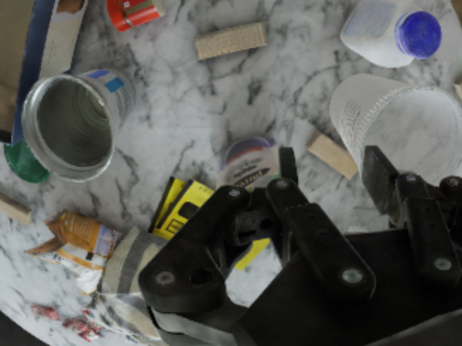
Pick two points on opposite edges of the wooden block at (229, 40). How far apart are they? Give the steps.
Actual size: about 7.6 cm
Opposite edges: (196, 48), (265, 32)
Size in the image = sqrt((265 - 196)^2 + (48 - 32)^2) = 71 px
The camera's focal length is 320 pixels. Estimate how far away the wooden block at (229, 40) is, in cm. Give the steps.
Distance from the camera = focal length * actual size / size in the image = 320 * 7.6 / 71 = 34.3 cm
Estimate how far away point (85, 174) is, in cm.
26.2
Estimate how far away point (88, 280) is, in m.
0.36
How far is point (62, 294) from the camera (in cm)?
45.6
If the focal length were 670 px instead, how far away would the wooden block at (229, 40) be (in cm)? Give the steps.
Distance from the camera = focal length * actual size / size in the image = 670 * 7.6 / 71 = 71.7 cm
